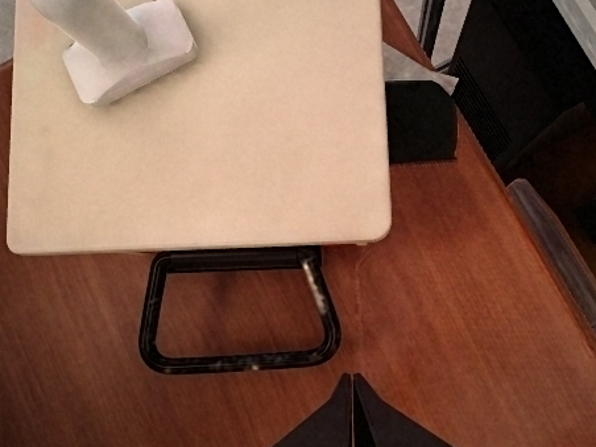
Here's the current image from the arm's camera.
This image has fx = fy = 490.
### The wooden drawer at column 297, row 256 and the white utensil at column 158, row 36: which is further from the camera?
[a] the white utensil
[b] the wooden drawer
[b]

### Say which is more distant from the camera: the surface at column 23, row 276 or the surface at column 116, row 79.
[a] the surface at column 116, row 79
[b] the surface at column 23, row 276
[b]

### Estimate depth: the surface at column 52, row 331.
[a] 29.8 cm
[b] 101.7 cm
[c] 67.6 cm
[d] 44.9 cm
[a]

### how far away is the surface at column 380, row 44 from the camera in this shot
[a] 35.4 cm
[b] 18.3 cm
[b]

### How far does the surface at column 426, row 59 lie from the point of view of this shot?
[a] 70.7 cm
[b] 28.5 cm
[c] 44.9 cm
[b]

